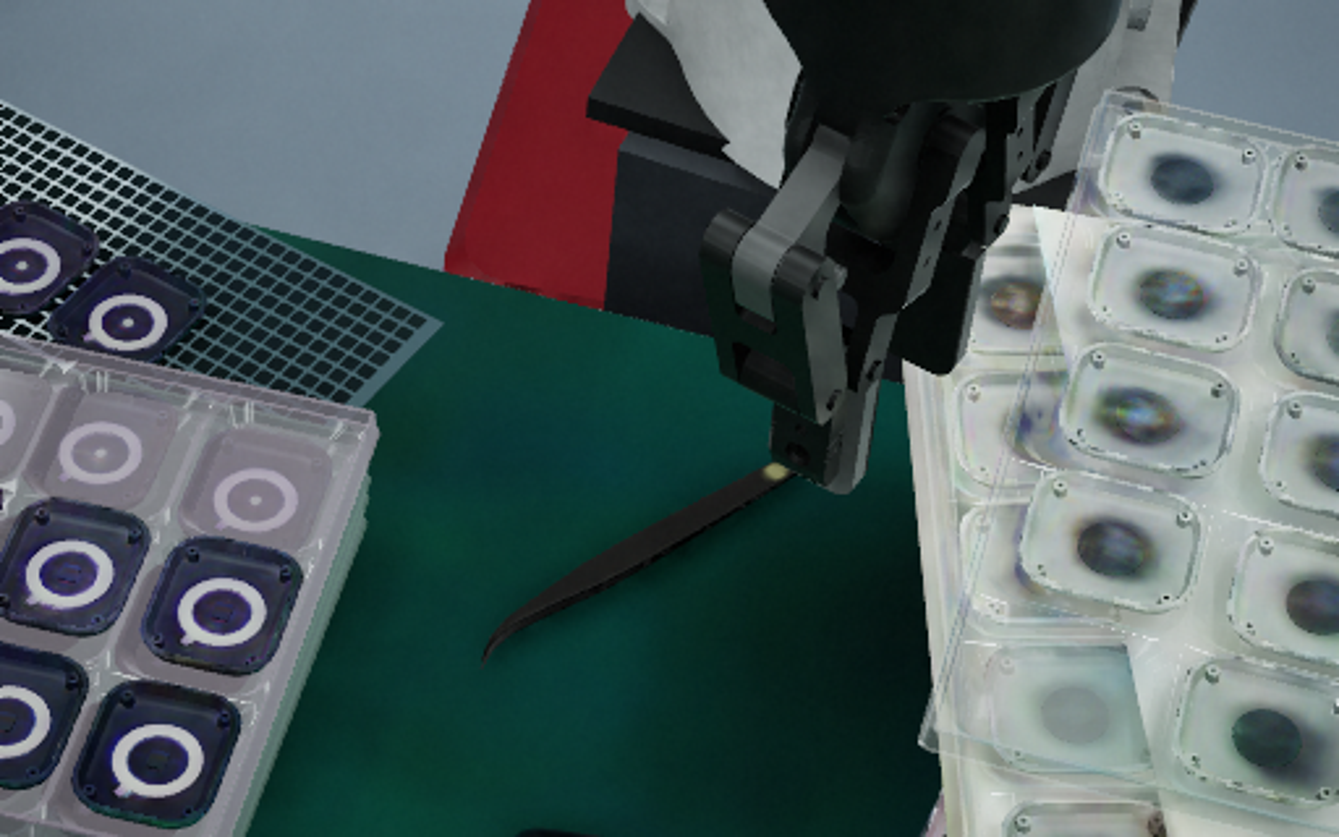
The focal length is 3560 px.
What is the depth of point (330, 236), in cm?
214.0
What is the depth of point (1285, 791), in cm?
79.4
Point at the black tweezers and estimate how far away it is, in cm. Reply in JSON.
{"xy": [673, 527], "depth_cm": 104.1}
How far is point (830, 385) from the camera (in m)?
0.739
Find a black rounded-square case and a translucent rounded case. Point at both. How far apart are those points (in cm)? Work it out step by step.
Black rounded-square case: pixel (176, 738), depth ≈ 92.8 cm
Translucent rounded case: pixel (1094, 545), depth ≈ 83.4 cm
Gap in the image plane ≈ 23.4 cm
Depth gap = 92.8 - 83.4 = 9.4 cm
Total distance = √(gap in the image plane² + depth gap²) = √(23.4² + 9.4²) = 25.2 cm
